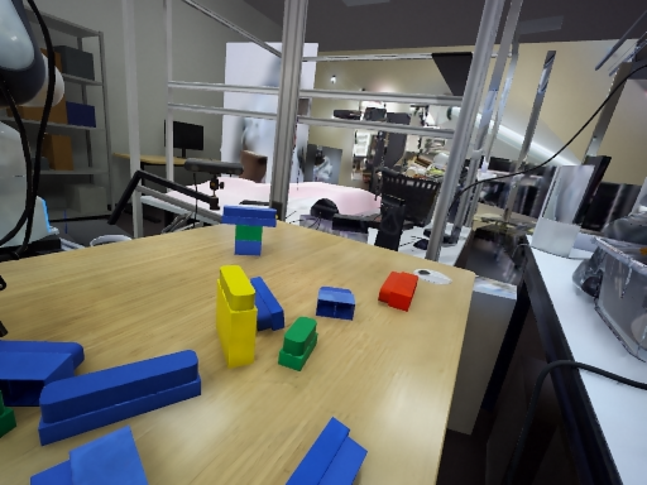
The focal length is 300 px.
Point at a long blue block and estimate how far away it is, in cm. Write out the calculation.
Location: (96, 403)
Edge pixels: (108, 368), (124, 419)
Size in the image = sqrt((124 - 108)^2 + (419 - 368)^2) = 53 px
True size: about 4.9 cm
Distance from the camera = focal length * true size / size in the image = 300 * 4.9 / 53 = 27.7 cm
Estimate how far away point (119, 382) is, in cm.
27.5
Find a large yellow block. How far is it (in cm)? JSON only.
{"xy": [234, 292], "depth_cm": 34.7}
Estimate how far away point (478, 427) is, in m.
1.302
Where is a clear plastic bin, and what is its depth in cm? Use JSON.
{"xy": [626, 315], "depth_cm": 46.6}
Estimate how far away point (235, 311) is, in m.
0.346
